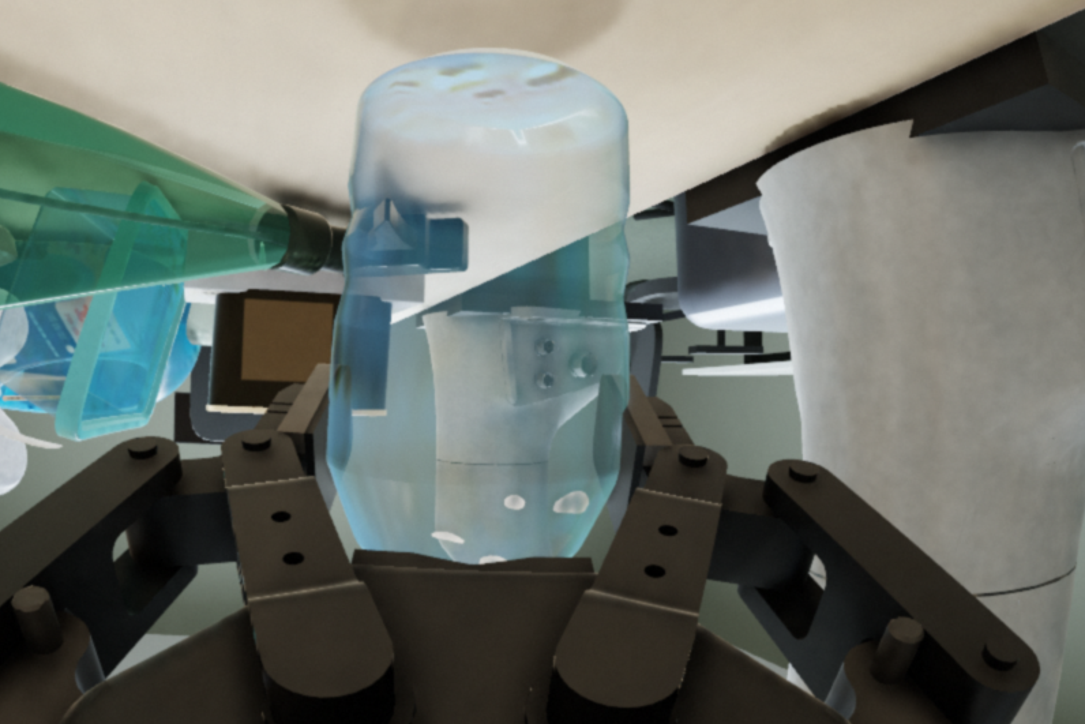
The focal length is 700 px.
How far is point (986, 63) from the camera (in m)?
0.140
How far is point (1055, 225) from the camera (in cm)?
14.7
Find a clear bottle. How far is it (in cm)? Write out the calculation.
Position in the image: (494, 141)
Endpoints: (340, 300), (625, 311)
Apparent size = √((625 − 340)² + (311 − 300)²) = 285 px
Actual size ≈ 5.4 cm
Distance = focal length × actual size ÷ apparent size = 700 × 5.4 ÷ 285 = 13.3 cm
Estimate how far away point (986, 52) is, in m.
0.138
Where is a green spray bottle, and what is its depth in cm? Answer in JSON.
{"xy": [29, 212], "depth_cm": 17.1}
